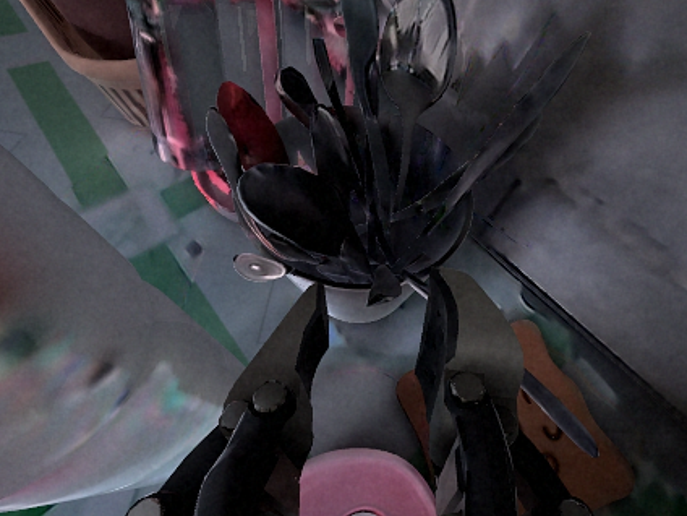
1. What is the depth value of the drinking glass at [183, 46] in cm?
24.3 cm
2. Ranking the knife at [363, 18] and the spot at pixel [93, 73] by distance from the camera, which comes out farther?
the spot at pixel [93, 73]
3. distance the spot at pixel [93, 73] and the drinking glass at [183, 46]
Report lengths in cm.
14.8 cm
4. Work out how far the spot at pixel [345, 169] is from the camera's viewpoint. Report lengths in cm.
16.3 cm
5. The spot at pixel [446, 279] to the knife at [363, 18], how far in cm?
7.2 cm
